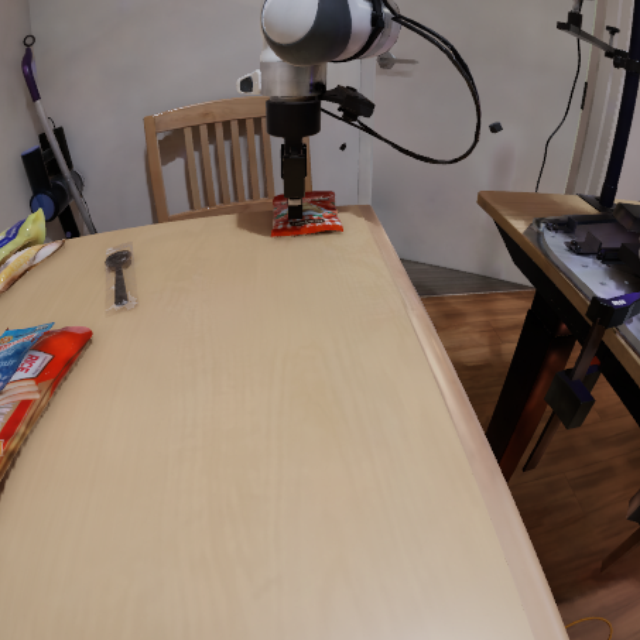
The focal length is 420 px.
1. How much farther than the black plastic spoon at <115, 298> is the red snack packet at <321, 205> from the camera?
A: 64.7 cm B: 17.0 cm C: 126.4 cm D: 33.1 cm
B: 17.0 cm
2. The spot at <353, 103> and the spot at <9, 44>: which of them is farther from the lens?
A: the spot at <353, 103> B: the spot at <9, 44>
B: the spot at <9, 44>
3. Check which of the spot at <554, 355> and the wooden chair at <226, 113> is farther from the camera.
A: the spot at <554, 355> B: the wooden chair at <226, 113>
B: the wooden chair at <226, 113>
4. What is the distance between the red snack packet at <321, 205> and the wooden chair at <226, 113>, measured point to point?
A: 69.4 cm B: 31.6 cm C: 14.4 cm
A: 69.4 cm
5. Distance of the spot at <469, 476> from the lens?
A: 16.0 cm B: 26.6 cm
B: 26.6 cm
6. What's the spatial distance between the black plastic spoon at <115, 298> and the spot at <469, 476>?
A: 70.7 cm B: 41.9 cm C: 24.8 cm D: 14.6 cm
B: 41.9 cm
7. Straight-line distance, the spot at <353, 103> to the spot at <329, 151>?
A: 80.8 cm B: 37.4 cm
A: 80.8 cm
